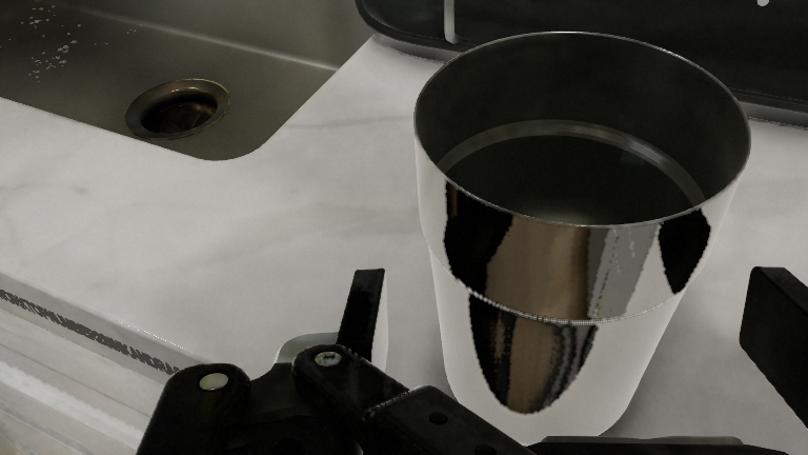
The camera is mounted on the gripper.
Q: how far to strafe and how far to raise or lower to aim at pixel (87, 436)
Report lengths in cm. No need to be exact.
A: left 25 / down 21
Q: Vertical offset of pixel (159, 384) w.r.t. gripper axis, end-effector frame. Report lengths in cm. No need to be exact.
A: down 10
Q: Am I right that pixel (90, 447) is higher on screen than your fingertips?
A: no
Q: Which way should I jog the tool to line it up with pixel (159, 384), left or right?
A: left
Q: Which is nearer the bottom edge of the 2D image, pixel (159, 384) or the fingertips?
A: pixel (159, 384)
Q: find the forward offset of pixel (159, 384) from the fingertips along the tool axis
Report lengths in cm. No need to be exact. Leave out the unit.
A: 9
